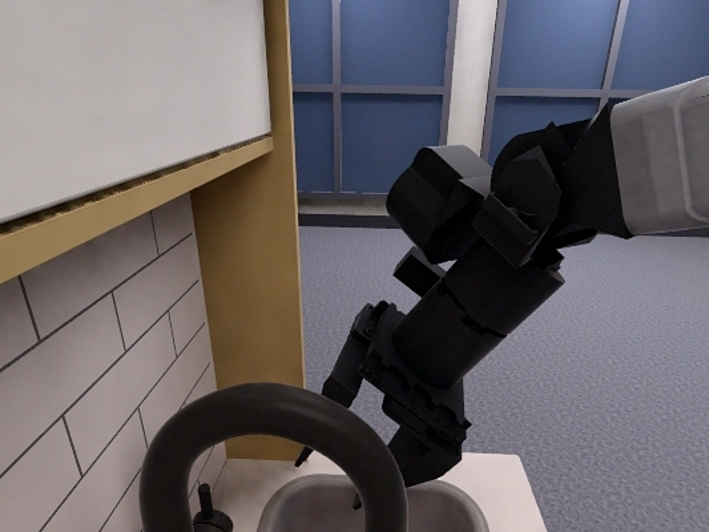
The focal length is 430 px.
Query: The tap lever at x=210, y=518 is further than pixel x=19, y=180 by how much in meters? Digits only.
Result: 0.200
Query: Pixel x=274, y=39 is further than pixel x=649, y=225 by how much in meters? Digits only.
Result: 0.101
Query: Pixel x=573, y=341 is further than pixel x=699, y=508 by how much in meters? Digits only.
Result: 0.733
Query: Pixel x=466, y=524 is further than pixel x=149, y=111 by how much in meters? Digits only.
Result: 0.208
